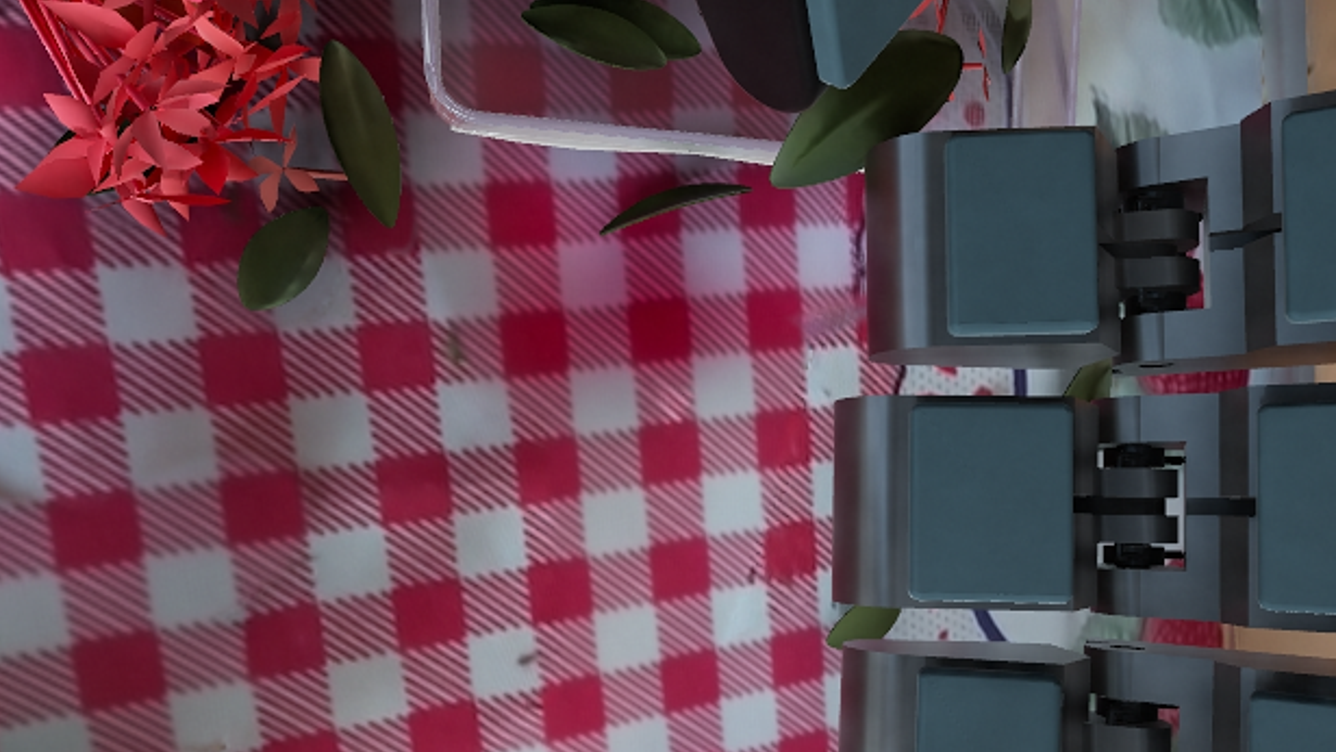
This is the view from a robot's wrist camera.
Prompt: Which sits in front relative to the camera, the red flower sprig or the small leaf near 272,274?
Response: the red flower sprig

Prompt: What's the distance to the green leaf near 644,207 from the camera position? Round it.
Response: ~16 centimeters

